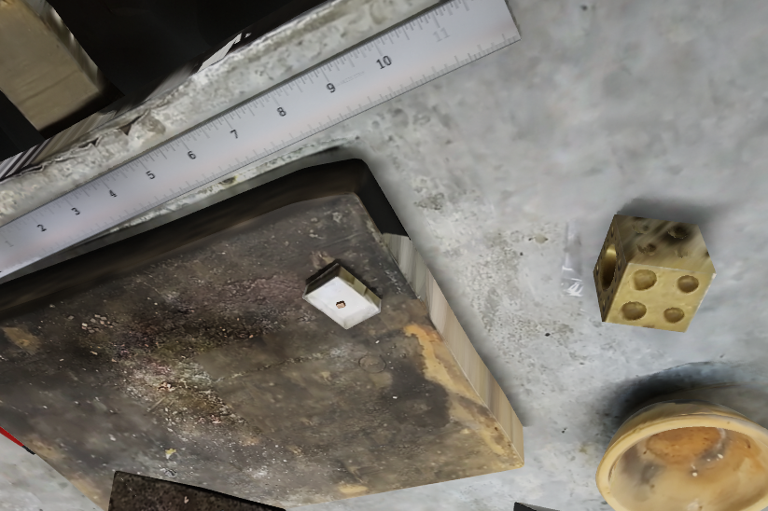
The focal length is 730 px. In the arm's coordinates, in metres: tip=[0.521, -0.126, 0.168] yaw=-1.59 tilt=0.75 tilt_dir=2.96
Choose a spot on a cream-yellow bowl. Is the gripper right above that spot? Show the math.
Cream-yellow bowl: at (703, 481)
Spot straight below the gripper: (405, 208)
Gap right in the picture ≈ 0.181 m
Gap up in the picture ≈ -0.167 m
Picture right, in the arm's axes = (cos(yaw), sin(yaw)) = (cos(-1.59), sin(-1.59)) = (-0.019, -1.000)
Picture up, in the arm's axes = (-sin(yaw), cos(yaw)) = (1.000, -0.019)
Move = gap right × picture right + gap up × picture up = 0.181 × (-0.019, -1.000) + (-0.167) × (1.000, -0.019) = (-0.170, -0.178) m
Goal = tip + move = (0.521, -0.126) + (-0.170, -0.178) = (0.351, -0.304) m
Length of the move = √((-0.170)² + (-0.178)²) = 0.246 m
Lined up (within 0.02 m)? 0.246 ≥ 0.02, so no
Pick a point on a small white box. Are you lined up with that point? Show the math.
Small white box: at (315, 293)
Spot straight below the gripper: (405, 208)
Gap right in the picture ≈ -0.038 m
Gap up in the picture ≈ -0.024 m
Picture right, in the arm's axes = (cos(yaw), sin(yaw)) = (cos(-1.59), sin(-1.59)) = (-0.019, -1.000)
Picture up, in the arm's axes = (-sin(yaw), cos(yaw)) = (1.000, -0.019)
Move = gap right × picture right + gap up × picture up = -0.038 × (-0.019, -1.000) + (-0.024) × (1.000, -0.019) = (-0.023, 0.038) m
Goal = tip + move = (0.521, -0.126) + (-0.023, 0.038) = (0.498, -0.088) m
Length of the move = √((-0.023)² + 0.038²) = 0.044 m
Lined up (within 0.02 m)? 0.044 ≥ 0.02, so no
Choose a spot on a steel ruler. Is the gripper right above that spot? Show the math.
Steel ruler: at (328, 84)
Spot straight below the gripper: (405, 208)
Gap right in the picture ≈ -0.034 m
Gap up in the picture ≈ 0.063 m
Picture right, in the arm's axes = (cos(yaw), sin(yaw)) = (cos(-1.59), sin(-1.59)) = (-0.019, -1.000)
Picture up, in the arm's axes = (-sin(yaw), cos(yaw)) = (1.000, -0.019)
Move = gap right × picture right + gap up × picture up = -0.034 × (-0.019, -1.000) + 0.063 × (1.000, -0.019) = (0.064, 0.033) m
Goal = tip + move = (0.521, -0.126) + (0.064, 0.033) = (0.585, -0.093) m
Length of the move = √(0.064² + 0.033²) = 0.072 m
Lined up (within 0.02 m)? 0.072 ≥ 0.02, so no
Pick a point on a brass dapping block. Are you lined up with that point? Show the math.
Brass dapping block: at (658, 275)
Spot straight below the gripper: (405, 208)
Gap right in the picture ≈ 0.110 m
Gap up in the picture ≈ 0.000 m
Picture right, in the arm's axes = (cos(yaw), sin(yaw)) = (cos(-1.59), sin(-1.59)) = (-0.019, -1.000)
Picture up, in the arm's axes = (-sin(yaw), cos(yaw)) = (1.000, -0.019)
Move = gap right × picture right + gap up × picture up = 0.110 × (-0.019, -1.000) + 0.000 × (1.000, -0.019) = (-0.002, -0.110) m
Goal = tip + move = (0.521, -0.126) + (-0.002, -0.110) = (0.519, -0.236) m
Length of the move = √((-0.002)² + (-0.110)²) = 0.110 m
Lined up (within 0.02 m)? 0.110 ≥ 0.02, so no
